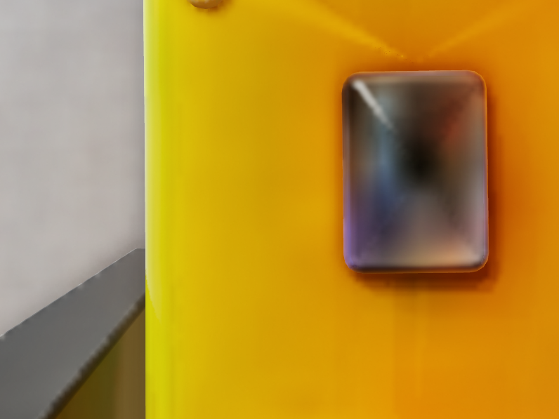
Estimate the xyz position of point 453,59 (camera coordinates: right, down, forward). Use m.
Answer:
(0.014, -0.012, 0.081)

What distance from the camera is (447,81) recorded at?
0.08 meters

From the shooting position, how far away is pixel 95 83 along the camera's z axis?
0.14 meters

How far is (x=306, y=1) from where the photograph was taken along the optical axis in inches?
3.20

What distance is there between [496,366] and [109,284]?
0.04 meters

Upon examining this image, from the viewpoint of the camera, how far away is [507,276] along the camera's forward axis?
80 mm

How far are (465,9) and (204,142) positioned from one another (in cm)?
2.3

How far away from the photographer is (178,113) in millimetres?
82

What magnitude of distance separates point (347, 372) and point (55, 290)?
68 mm

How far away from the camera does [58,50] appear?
0.14 m

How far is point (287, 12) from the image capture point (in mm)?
81

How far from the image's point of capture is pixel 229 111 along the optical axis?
8.2 cm

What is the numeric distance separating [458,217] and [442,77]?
1.1 cm

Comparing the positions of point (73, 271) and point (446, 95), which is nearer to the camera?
point (446, 95)

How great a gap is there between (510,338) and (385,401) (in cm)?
1.1

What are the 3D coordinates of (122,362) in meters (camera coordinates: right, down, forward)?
(-0.013, 0.013, 0.086)

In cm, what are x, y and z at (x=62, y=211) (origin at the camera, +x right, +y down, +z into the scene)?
(-2.9, 0.0, 13.8)

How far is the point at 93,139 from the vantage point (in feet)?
0.45

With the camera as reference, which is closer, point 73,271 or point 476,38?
point 476,38
